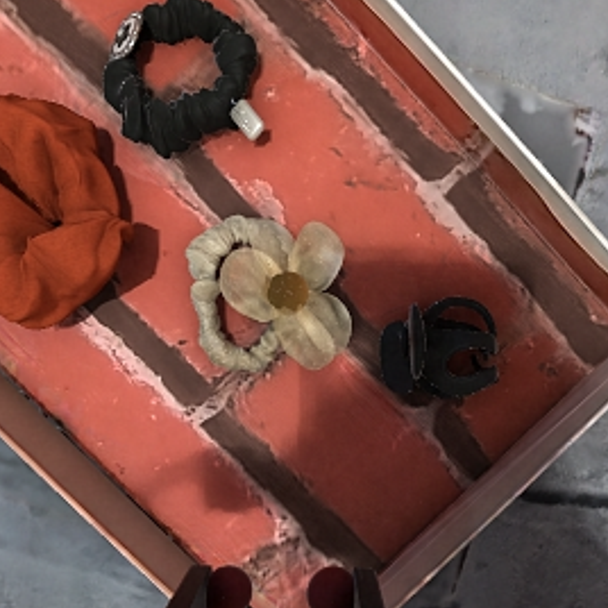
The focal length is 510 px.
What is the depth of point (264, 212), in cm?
24.4
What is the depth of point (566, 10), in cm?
24.6
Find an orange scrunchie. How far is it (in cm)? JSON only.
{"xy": [26, 155], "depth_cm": 20.8}
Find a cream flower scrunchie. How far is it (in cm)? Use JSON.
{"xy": [259, 271], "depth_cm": 22.5}
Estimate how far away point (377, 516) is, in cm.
25.5
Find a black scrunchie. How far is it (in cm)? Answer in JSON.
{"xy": [121, 82], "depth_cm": 22.9}
